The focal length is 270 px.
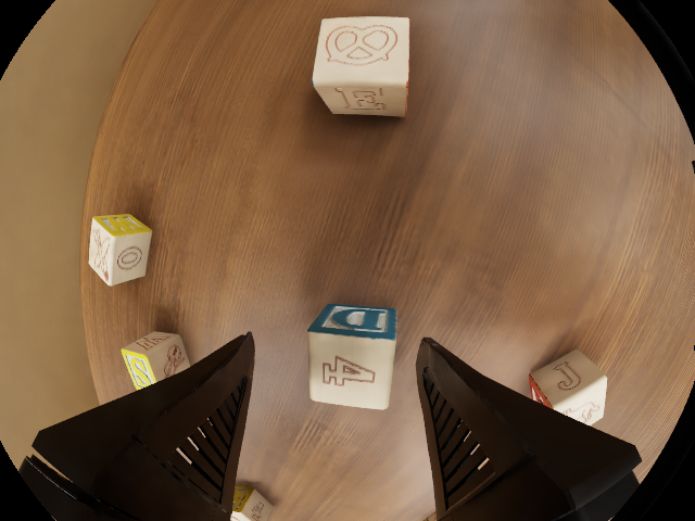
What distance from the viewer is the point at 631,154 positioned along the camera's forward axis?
2.95 inches

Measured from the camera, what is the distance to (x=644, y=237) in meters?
0.08

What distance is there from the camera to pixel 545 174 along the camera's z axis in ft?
0.29

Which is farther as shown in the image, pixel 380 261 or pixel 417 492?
pixel 417 492

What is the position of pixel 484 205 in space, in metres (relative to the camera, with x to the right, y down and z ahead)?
(0.055, -0.022, 0.097)

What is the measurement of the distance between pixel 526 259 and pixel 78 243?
12.46 inches

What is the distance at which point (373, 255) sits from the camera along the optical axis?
109 mm

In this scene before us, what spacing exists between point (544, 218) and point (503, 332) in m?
0.05

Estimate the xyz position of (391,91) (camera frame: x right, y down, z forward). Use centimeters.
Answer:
(1.4, -5.4, 7.3)

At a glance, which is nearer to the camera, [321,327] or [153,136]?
[321,327]

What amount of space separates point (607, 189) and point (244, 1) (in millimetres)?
218

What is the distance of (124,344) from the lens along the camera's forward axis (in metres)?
0.16

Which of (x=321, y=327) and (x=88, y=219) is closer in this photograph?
(x=321, y=327)

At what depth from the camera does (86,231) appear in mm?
147

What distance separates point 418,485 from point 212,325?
0.16 meters

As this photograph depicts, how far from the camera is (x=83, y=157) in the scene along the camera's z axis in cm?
12.9

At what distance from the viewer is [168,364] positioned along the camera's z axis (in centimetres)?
12.3
